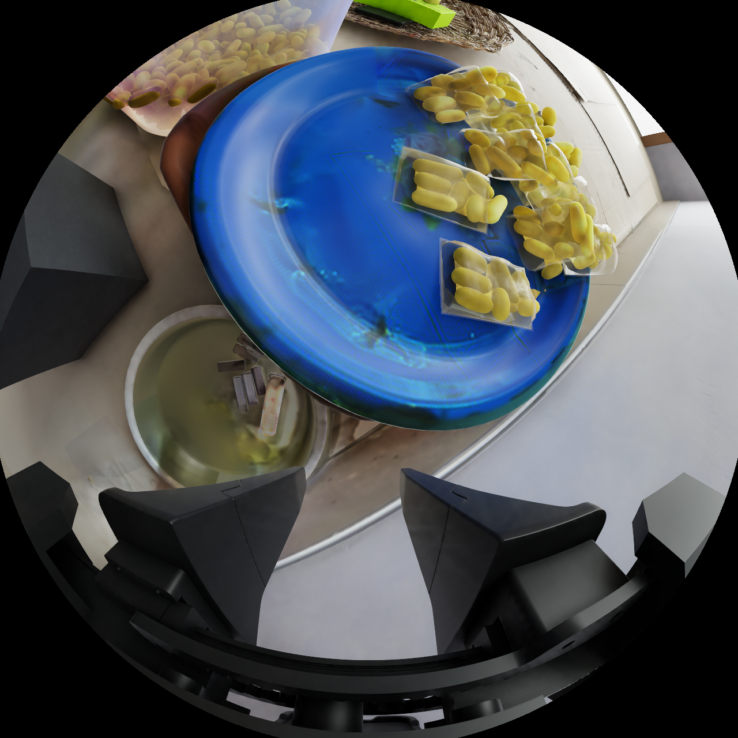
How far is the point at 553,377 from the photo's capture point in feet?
0.67

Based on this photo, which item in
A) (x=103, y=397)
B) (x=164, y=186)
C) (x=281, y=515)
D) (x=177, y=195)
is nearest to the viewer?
(x=281, y=515)

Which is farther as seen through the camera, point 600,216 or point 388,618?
point 600,216

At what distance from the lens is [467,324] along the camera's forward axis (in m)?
0.18

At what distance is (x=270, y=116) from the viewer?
0.11 metres

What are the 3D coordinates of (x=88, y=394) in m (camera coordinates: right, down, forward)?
(-0.331, 0.030, 0.179)

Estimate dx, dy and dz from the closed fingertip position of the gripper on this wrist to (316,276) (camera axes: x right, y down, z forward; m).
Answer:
(-0.025, -0.101, 0.045)

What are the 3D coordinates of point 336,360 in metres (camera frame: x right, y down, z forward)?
(-0.017, -0.005, 0.138)

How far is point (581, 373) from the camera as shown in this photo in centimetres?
19.5

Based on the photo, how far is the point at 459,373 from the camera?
0.569ft

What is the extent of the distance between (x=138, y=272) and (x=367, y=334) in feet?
0.74

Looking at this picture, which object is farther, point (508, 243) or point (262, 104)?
point (508, 243)

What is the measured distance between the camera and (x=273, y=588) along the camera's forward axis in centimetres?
15.3

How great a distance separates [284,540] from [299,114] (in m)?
0.26

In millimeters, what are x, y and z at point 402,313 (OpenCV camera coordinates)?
(22, -36, 166)

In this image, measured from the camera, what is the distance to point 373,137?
0.468ft

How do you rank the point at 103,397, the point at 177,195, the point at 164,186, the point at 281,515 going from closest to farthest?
the point at 281,515 < the point at 177,195 < the point at 164,186 < the point at 103,397

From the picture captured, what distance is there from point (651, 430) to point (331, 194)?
27.7cm

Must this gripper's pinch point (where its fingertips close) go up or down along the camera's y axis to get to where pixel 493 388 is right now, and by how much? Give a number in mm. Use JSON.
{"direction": "up", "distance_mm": 31}

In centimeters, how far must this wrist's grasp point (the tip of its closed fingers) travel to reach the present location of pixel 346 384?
5.0

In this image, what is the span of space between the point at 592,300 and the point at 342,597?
44.0cm

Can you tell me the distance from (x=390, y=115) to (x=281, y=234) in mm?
145

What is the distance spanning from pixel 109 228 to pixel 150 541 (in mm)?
266

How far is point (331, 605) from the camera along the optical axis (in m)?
0.13

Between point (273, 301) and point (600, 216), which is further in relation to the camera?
point (600, 216)

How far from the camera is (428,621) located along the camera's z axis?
95 mm

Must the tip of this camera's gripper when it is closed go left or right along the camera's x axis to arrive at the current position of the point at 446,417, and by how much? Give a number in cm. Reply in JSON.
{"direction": "right", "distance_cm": 5.6}
